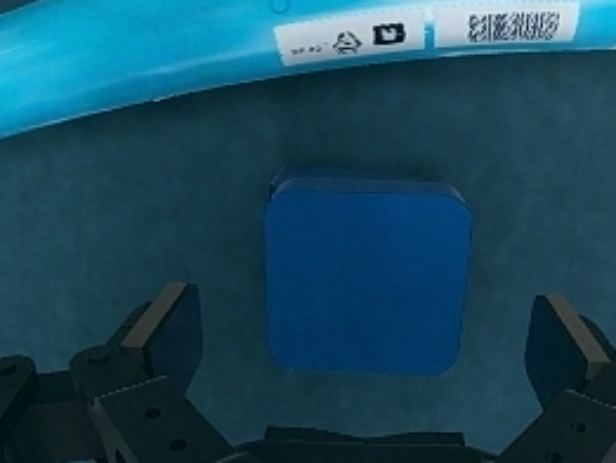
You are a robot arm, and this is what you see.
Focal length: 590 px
Could a parallel gripper set to 0.14 m close around the blue block?
(A) No (B) Yes
Answer: (B) Yes
